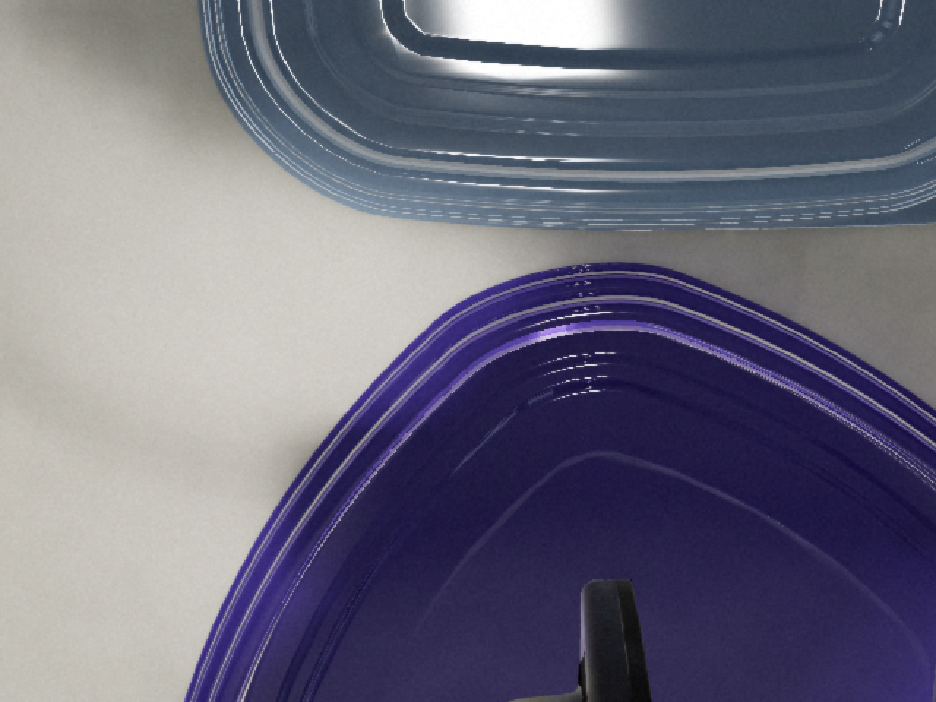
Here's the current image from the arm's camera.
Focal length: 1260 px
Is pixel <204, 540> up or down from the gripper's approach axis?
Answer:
Down
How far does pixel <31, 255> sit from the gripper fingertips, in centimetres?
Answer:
15.5 centimetres
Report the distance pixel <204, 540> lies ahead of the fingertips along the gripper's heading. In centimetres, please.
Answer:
8.6 centimetres
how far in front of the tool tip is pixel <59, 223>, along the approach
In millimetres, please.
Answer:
85 millimetres
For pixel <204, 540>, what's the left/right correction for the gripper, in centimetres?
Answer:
Left by 9.7 centimetres
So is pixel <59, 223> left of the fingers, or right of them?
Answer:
Left
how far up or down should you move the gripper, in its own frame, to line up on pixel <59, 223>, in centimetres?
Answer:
Up by 4.3 centimetres
